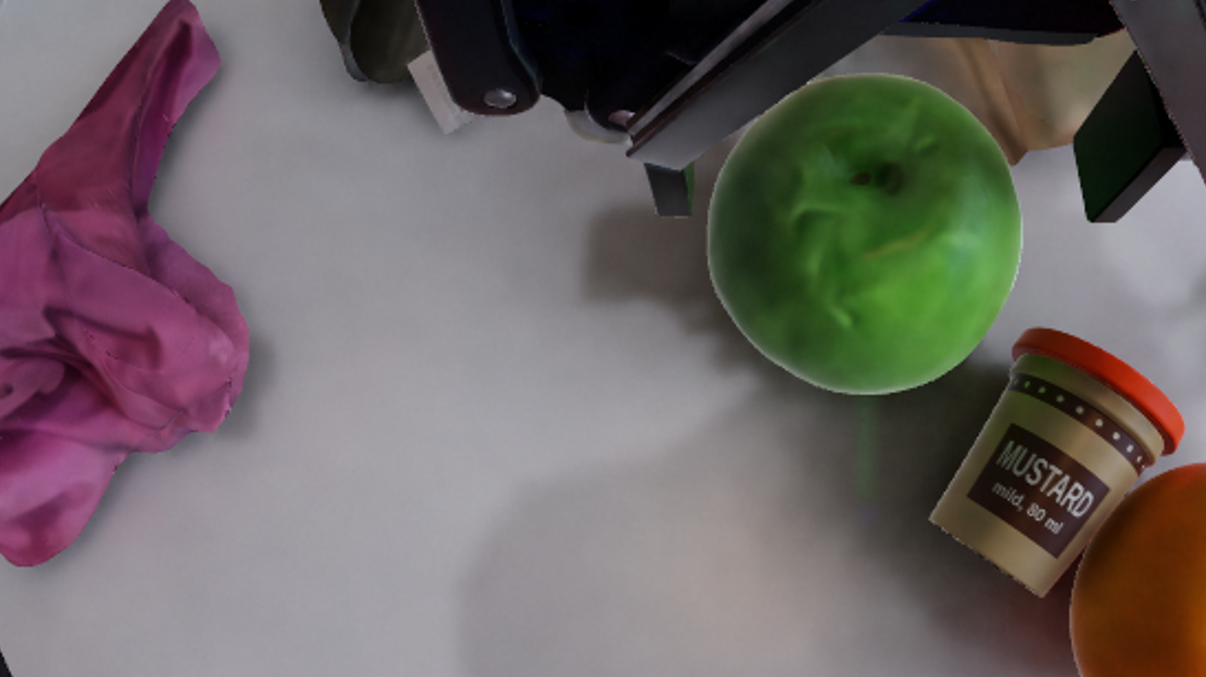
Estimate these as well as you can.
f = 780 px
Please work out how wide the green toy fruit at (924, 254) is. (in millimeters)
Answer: 71 mm.
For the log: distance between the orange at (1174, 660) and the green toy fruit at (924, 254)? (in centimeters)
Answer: 10.8 cm.
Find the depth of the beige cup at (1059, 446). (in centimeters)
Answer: 16.5 cm.
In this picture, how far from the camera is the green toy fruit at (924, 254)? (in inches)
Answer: 6.1 in.
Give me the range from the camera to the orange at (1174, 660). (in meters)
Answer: 0.138 m.
